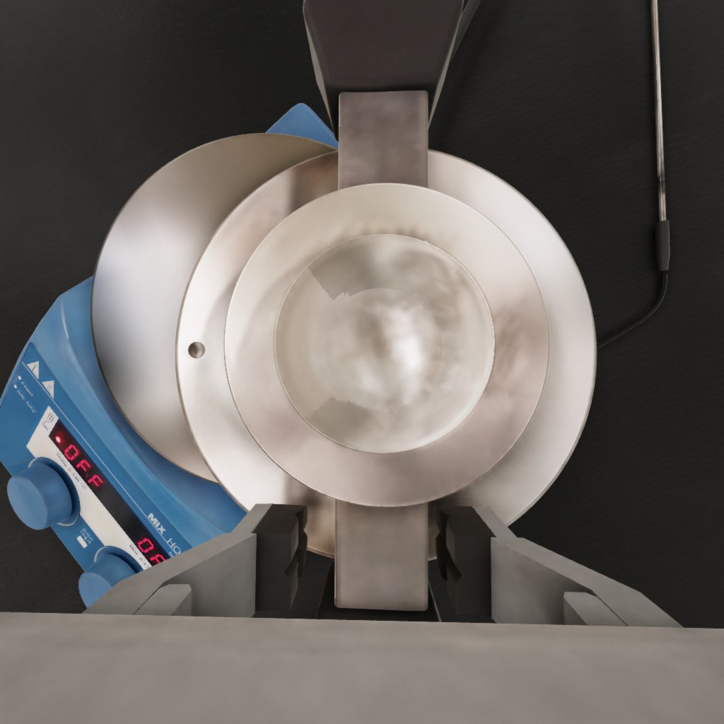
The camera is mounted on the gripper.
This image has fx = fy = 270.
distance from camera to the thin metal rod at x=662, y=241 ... 172 millimetres.
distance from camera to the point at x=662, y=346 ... 176 millimetres.
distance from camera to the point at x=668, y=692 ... 24 millimetres.
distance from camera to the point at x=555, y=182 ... 181 millimetres.
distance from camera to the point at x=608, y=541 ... 174 millimetres.
